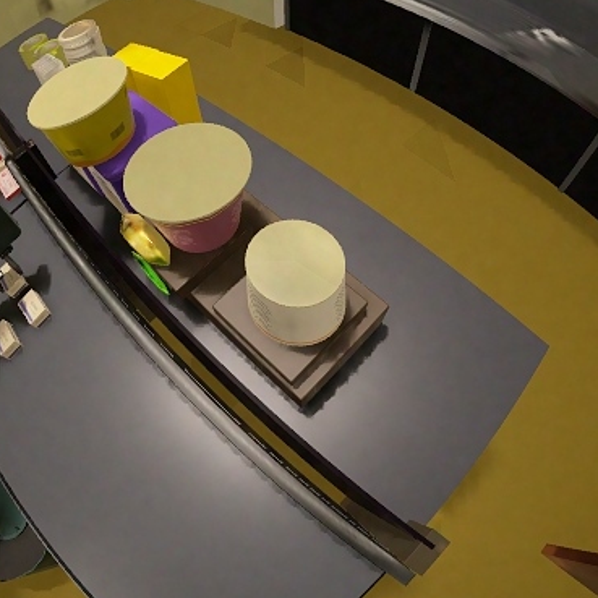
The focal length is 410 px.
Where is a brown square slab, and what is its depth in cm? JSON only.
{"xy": [277, 357], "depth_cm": 47.9}
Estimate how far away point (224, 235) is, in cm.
51.3
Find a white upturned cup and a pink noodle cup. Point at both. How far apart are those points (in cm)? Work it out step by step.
White upturned cup: pixel (277, 300), depth ≈ 40.3 cm
Pink noodle cup: pixel (213, 158), depth ≈ 45.9 cm
Difference across the image ≈ 18.5 cm
Depth difference = 45.9 - 40.3 = 5.6 cm
Distance = √(difference across the image² + depth difference²) = √(18.5² + 5.6²) = 19.3 cm
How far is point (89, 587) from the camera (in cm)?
41.1
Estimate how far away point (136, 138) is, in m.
0.501
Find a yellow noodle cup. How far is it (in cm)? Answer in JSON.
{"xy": [91, 101], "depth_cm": 40.7}
